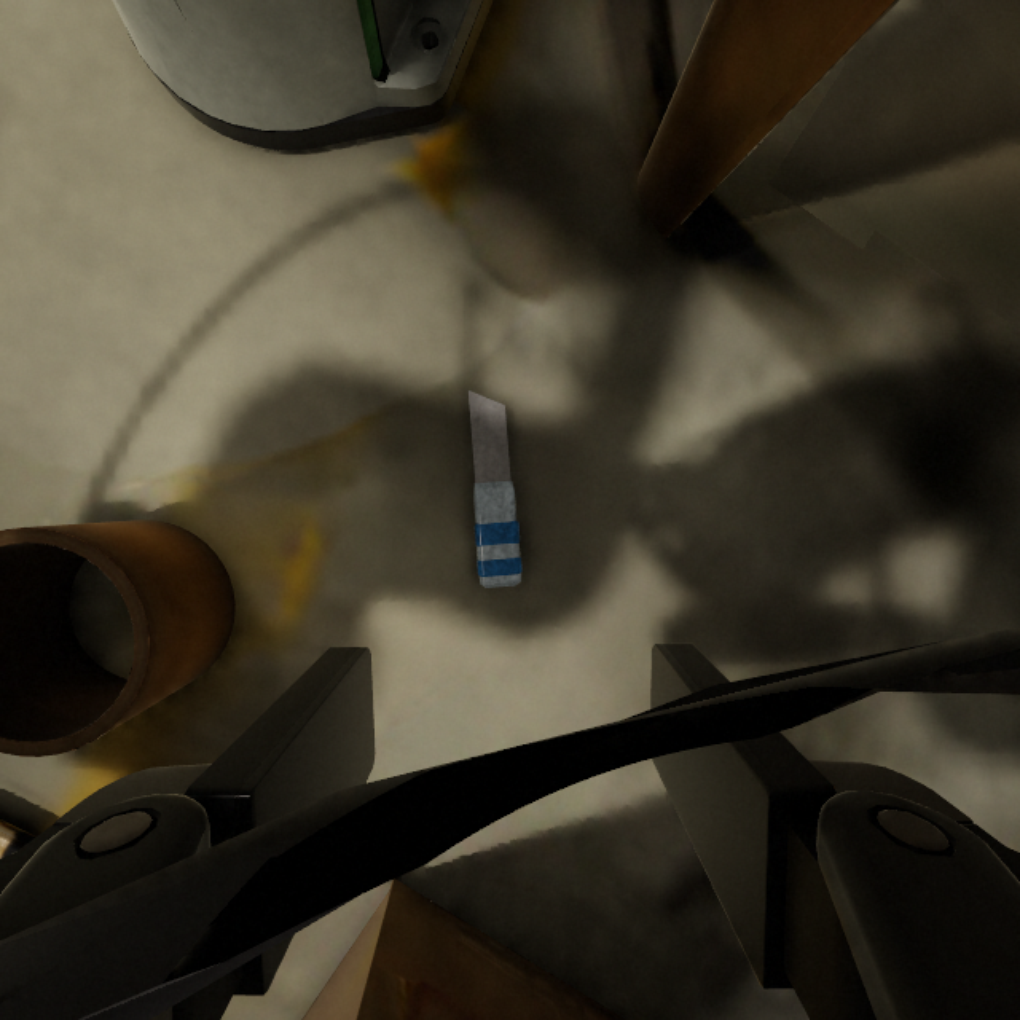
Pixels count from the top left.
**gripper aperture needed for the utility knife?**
2.0 cm

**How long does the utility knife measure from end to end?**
9.4 cm

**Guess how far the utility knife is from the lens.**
23.5 cm

